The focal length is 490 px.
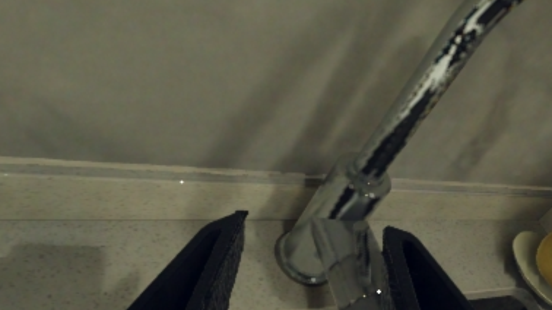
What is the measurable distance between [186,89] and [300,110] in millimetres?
86

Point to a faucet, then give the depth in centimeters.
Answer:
(357, 303), 31.9 centimeters

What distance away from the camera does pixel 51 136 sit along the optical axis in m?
0.320

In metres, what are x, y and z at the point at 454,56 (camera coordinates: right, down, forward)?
(0.102, -0.056, 0.271)

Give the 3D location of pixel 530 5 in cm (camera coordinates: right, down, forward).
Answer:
(18.7, -11.0, 34.3)

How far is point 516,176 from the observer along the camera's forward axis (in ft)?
1.717

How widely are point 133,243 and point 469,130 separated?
0.302m

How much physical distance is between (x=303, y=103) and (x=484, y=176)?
25.6cm

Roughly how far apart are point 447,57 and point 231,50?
131mm

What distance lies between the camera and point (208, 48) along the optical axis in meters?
0.301

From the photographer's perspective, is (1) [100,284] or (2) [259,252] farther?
(2) [259,252]

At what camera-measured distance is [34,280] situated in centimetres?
32.3

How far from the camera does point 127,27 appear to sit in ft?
0.909

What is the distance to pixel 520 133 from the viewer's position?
46.4cm

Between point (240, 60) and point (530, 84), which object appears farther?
point (530, 84)

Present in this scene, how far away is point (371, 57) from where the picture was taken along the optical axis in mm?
341

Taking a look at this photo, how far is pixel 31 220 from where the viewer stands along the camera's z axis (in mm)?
351
